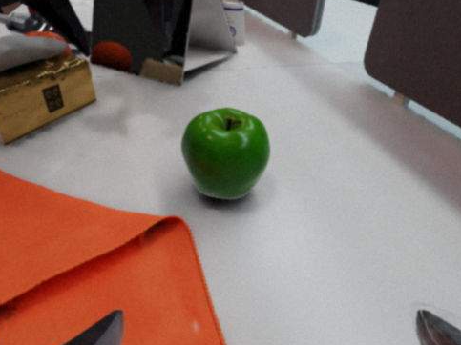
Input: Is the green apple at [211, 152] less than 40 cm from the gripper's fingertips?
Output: Yes
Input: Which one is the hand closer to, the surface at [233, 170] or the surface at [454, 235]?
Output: surface at [233, 170]
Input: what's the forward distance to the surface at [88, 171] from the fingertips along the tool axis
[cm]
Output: 21.8
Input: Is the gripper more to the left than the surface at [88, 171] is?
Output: No
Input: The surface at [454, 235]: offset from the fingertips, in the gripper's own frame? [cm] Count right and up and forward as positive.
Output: (17.8, -5.9, 17.4)
